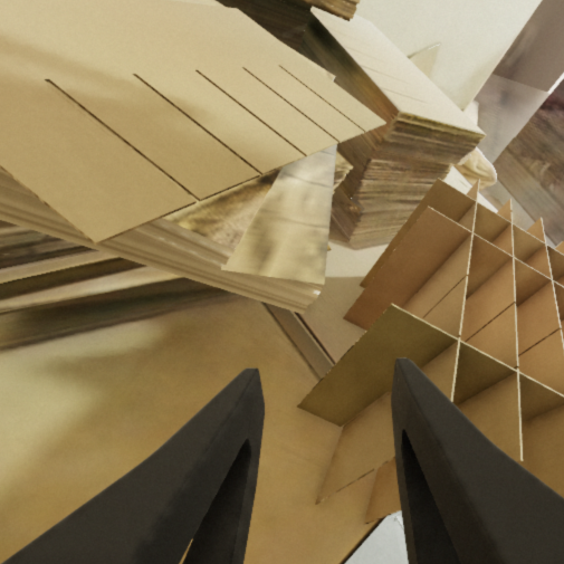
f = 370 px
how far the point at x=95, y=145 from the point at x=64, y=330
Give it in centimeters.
23.4cm
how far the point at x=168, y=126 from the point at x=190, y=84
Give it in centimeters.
6.2cm
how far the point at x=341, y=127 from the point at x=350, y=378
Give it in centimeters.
21.9cm
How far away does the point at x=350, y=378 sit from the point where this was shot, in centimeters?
32.2cm
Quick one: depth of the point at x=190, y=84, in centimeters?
27.6cm
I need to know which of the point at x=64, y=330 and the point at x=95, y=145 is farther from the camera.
The point at x=64, y=330
